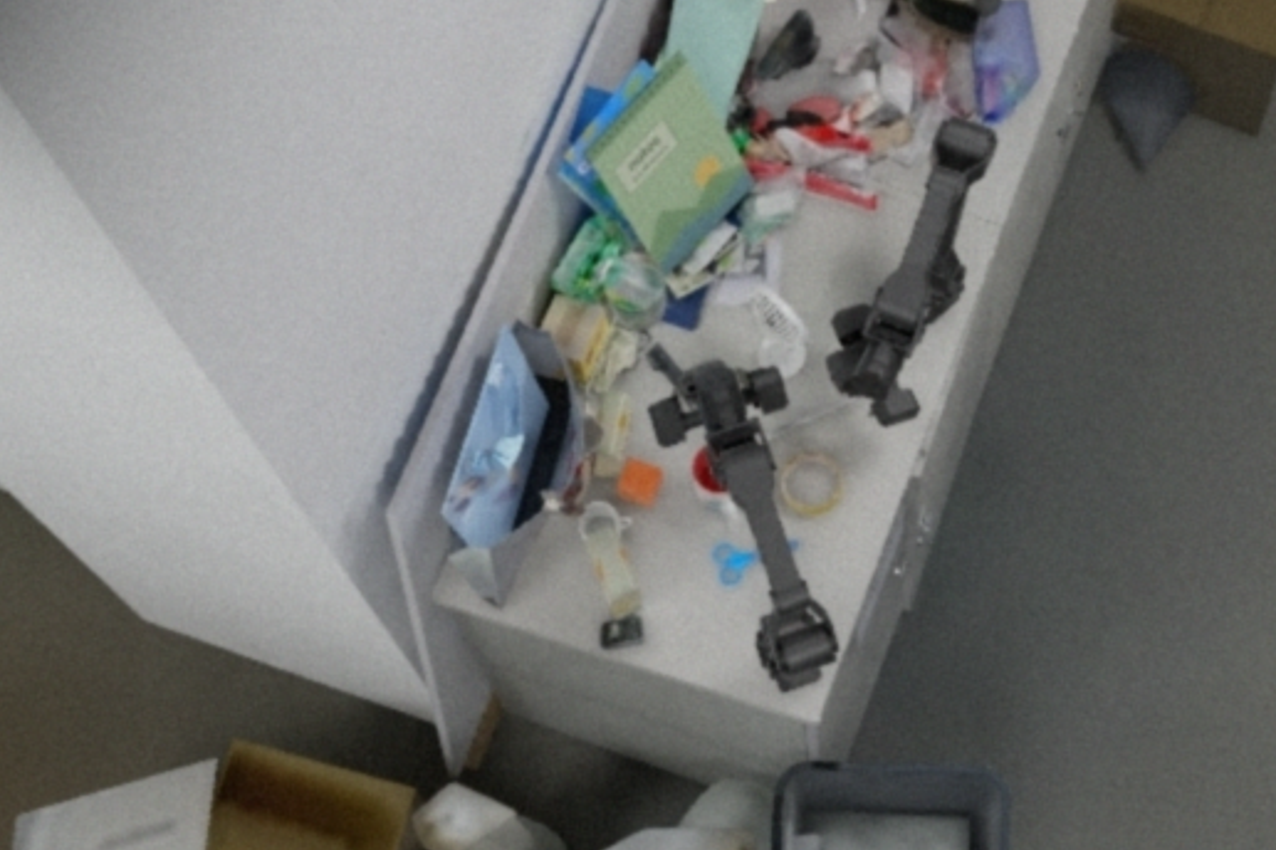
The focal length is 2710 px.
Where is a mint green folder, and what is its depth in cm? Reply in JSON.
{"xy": [728, 23], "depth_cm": 419.4}
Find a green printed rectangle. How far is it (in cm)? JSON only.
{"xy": [686, 166], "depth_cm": 403.1}
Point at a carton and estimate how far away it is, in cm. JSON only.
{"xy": [1230, 16], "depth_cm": 485.0}
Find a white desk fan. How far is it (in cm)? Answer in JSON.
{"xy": [792, 342], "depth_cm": 395.3}
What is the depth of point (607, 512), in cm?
398.4
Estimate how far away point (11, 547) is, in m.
4.847
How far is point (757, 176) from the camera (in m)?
4.155
